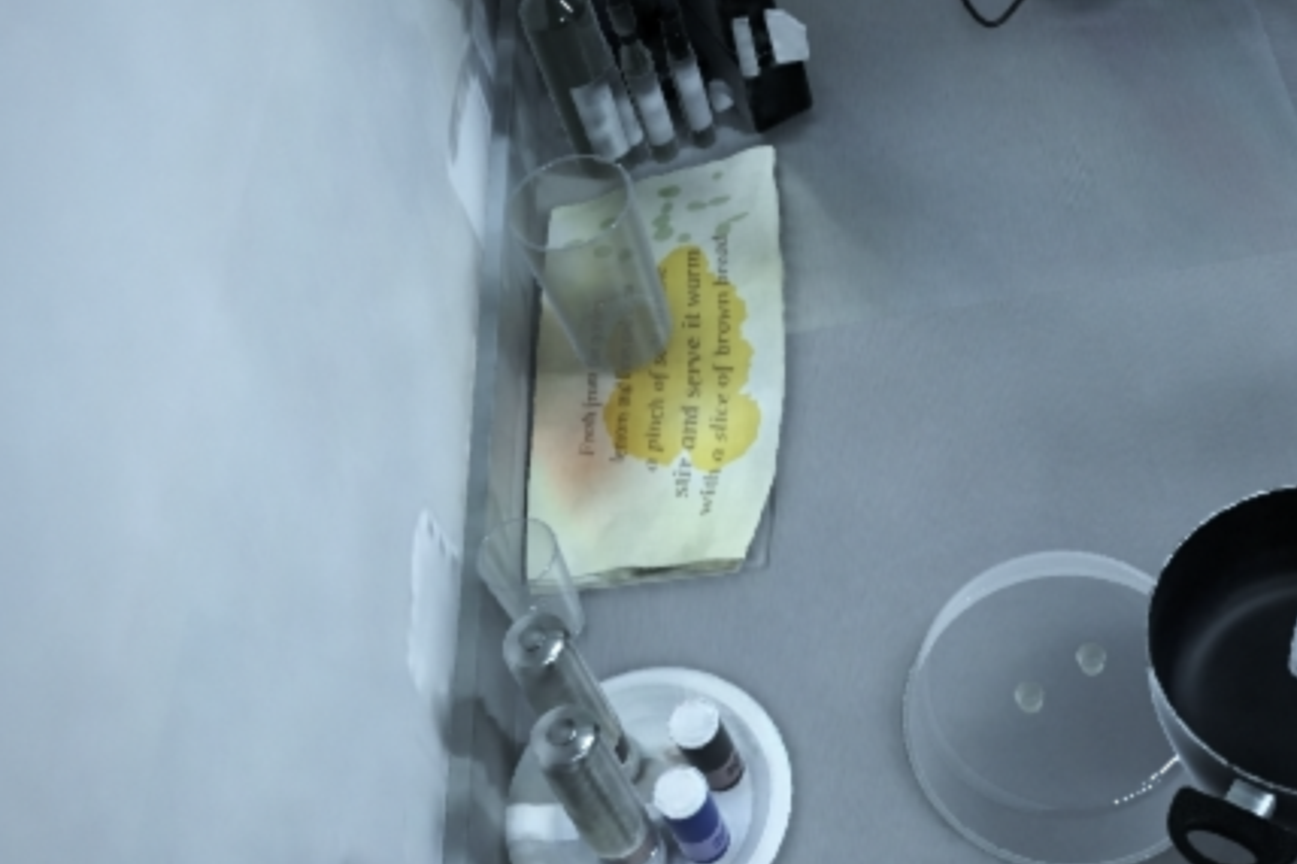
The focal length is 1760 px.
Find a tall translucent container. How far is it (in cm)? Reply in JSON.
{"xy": [598, 247], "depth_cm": 150.9}
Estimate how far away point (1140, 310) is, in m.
1.604
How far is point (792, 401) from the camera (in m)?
1.614
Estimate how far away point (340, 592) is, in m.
1.177
